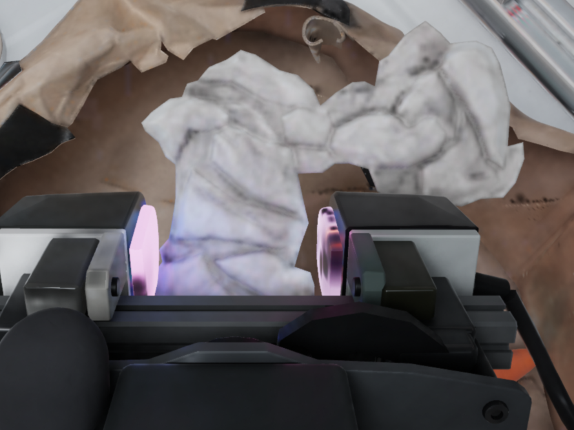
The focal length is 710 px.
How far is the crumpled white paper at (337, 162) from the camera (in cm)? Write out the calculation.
True size ≈ 8.0 cm
Edges: (175, 188), (508, 136)
Apparent size = sqrt((508 - 175)^2 + (188 - 136)^2) = 337 px
Distance = focal length * true size / apparent size = 710 * 8.0 / 337 = 16.9 cm
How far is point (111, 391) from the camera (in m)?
0.104
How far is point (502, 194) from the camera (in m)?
0.170
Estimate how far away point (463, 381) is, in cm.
10.3
